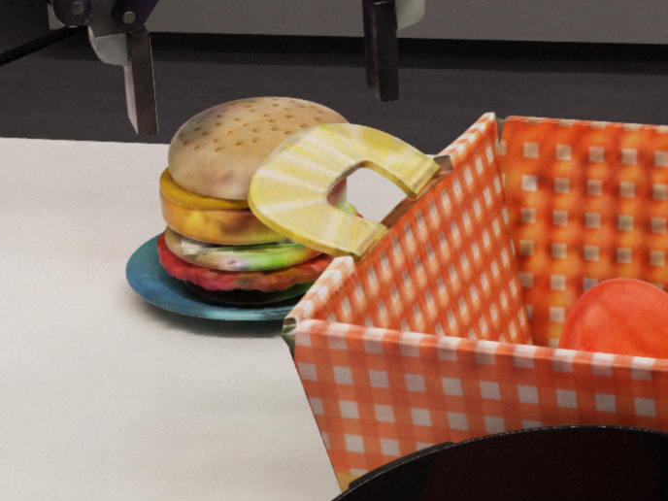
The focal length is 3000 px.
Along the camera's viewing axis, the surface at (217, 257) is 1050 millimeters out.
Measured from the camera, the lettuce at (262, 258) is 1046 millimeters away.
The surface at (517, 172) has a depth from the camera of 948 millimeters.
Weighing the surface at (663, 373) against the surface at (135, 192) for camera distance, the nearer is the surface at (663, 373).
distance from the lettuce at (262, 258) to the surface at (205, 491) is roughly 133 millimeters
Of the surface at (125, 165) and the surface at (205, 491), the one with the larger depth is the surface at (125, 165).
The surface at (193, 464) lies at roughly 954 millimeters from the camera.
